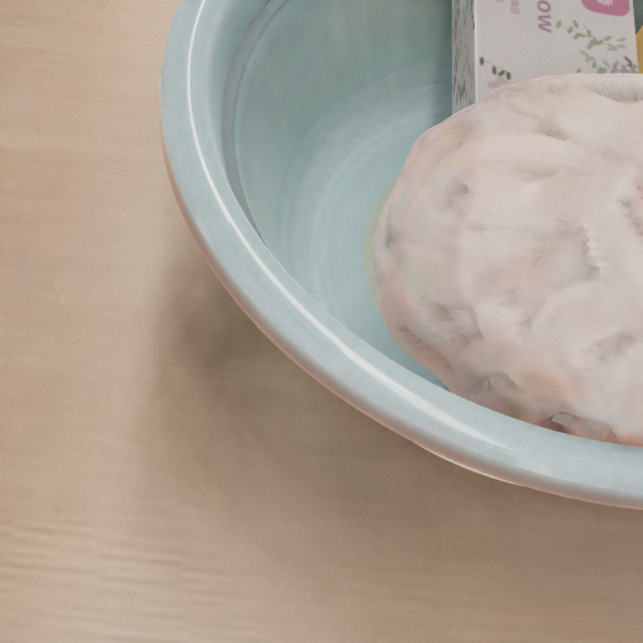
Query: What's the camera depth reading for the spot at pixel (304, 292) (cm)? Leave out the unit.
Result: 24.5
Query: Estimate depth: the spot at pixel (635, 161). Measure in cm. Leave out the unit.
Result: 22.4
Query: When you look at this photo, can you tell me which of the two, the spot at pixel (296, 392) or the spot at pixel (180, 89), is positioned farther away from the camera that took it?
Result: spot at pixel (296, 392)
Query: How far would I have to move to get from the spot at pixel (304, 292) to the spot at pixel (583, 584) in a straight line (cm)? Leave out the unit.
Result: 11.7
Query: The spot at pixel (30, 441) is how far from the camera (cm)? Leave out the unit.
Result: 30.4
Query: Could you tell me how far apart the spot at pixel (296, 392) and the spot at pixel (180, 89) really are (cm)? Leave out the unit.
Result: 9.3
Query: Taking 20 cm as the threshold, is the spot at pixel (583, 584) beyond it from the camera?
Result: yes
